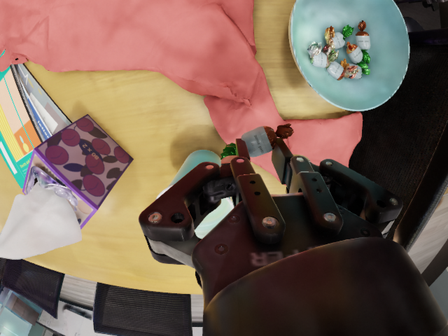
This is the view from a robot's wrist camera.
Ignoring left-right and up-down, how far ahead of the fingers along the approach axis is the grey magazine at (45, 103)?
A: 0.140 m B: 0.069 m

A: 0.140 m

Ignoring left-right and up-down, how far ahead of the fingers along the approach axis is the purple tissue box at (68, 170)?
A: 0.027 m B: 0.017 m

A: 0.027 m

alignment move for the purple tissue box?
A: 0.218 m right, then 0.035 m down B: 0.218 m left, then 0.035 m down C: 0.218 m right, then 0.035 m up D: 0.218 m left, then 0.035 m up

B: 0.218 m left, then 0.035 m down

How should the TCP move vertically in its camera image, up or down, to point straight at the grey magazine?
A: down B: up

B: up

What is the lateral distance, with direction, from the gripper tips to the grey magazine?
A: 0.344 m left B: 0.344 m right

A: 0.344 m left

